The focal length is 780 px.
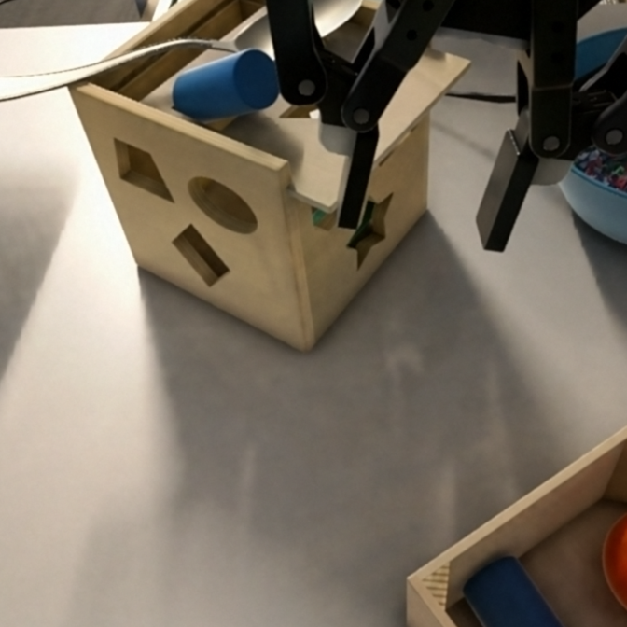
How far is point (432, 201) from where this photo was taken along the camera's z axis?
525 millimetres

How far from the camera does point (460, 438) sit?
0.414m

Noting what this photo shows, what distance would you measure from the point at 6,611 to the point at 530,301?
0.327 meters

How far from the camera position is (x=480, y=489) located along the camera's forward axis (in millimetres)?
396

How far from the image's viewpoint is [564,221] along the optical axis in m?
0.503

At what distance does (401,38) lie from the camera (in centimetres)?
21.9

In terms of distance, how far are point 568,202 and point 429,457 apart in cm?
20.2

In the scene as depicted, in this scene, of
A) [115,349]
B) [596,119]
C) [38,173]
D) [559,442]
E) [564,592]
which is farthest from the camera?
[38,173]

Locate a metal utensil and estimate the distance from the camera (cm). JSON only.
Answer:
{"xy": [26, 86], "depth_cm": 39.8}

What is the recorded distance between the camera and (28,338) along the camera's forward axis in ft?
1.578

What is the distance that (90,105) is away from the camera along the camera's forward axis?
1.314 ft

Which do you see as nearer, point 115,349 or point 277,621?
point 277,621

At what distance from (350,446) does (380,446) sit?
1.6 centimetres

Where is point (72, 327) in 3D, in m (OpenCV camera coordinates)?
(-0.150, 0.008, 0.484)

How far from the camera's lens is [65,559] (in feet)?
1.282

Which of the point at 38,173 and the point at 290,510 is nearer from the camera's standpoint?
the point at 290,510

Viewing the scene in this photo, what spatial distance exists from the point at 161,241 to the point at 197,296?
45 mm

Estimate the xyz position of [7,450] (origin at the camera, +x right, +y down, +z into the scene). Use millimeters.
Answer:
(-170, 76, 433)
